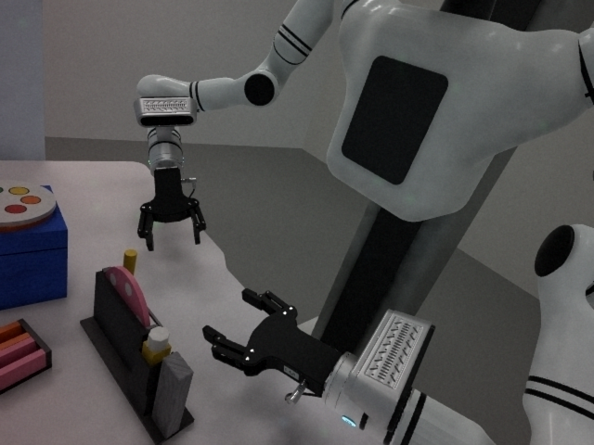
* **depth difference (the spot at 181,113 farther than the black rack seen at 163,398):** 21.3 cm.
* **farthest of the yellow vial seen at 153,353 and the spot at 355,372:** The yellow vial seen at 153,353.
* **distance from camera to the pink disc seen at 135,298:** 38.6 cm.
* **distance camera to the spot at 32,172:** 71.8 cm.
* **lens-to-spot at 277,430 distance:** 41.4 cm.
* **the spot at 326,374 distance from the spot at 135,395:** 20.7 cm.
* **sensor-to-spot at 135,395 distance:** 38.0 cm.
